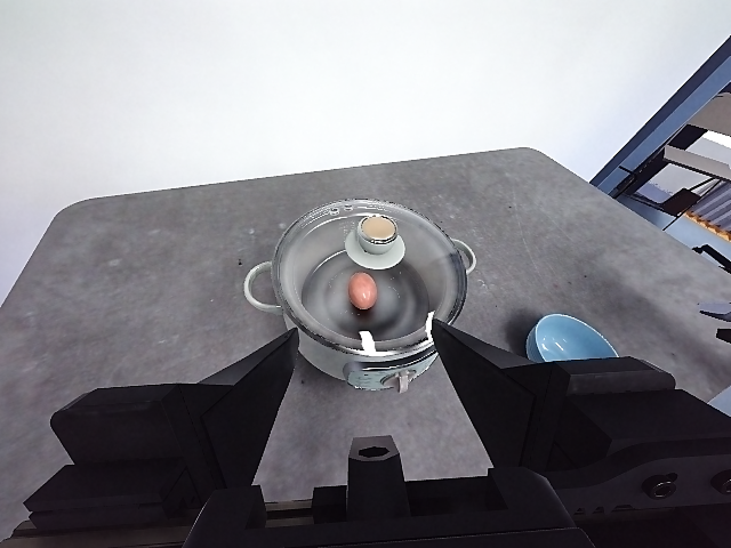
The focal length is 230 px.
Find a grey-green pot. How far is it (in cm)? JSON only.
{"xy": [403, 363], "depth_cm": 23.0}
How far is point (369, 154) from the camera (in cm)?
66.1
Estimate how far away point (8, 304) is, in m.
0.349
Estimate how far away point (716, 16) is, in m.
0.723
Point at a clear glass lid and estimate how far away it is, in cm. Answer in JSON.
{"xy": [352, 250], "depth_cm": 25.2}
